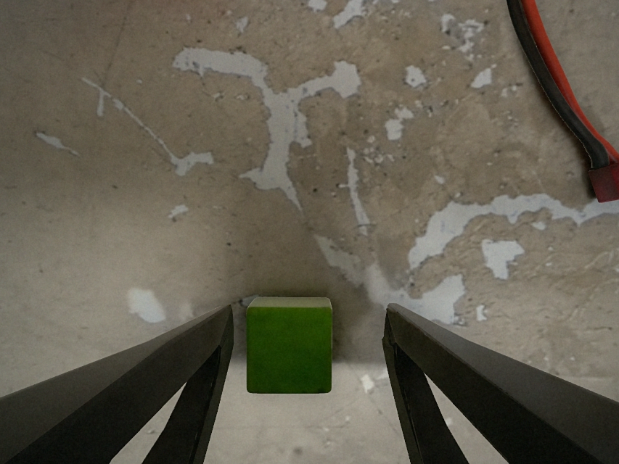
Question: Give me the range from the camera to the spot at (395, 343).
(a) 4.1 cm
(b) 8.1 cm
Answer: b

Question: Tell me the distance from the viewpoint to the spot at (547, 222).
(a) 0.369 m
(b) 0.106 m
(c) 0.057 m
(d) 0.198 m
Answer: b

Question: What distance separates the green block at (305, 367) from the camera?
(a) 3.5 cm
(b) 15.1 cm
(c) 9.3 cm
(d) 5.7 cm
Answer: c

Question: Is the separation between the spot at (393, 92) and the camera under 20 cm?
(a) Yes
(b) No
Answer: a

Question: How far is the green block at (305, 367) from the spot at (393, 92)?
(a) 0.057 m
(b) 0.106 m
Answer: b

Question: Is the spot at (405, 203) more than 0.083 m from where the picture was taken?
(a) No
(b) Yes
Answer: b

